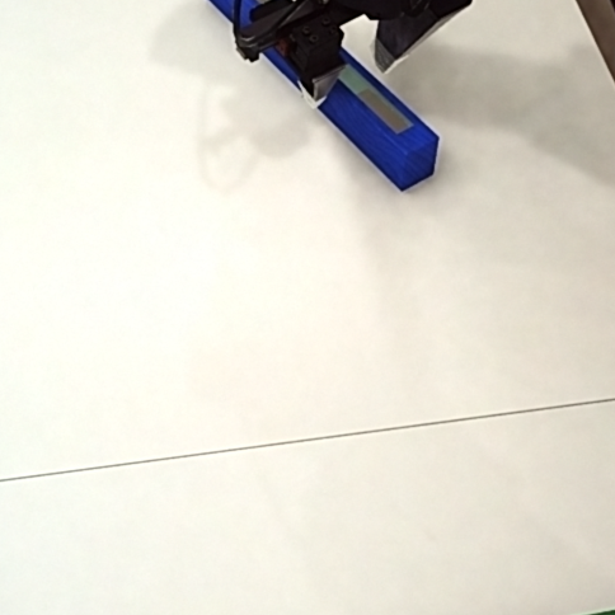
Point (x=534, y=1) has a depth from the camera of 77.3cm.
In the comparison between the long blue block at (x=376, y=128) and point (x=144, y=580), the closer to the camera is point (x=144, y=580).
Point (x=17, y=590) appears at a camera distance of 52.1cm.
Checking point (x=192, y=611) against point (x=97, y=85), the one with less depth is point (x=192, y=611).
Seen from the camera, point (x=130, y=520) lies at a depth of 54.3cm.
